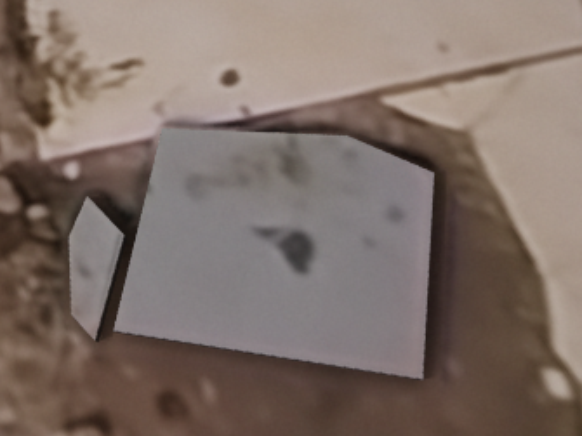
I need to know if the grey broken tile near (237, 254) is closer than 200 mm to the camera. Nope
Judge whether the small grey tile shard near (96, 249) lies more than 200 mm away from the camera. Yep
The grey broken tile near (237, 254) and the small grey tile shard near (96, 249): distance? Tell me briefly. Somewhere around 86 mm.
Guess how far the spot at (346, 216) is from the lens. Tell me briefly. It's about 381 mm away.
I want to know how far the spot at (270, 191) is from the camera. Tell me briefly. 386 mm or so.
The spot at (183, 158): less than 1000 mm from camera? Yep
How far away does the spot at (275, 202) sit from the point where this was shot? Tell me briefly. It's 384 mm away.
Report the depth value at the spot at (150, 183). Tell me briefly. I'd estimate 388 mm.
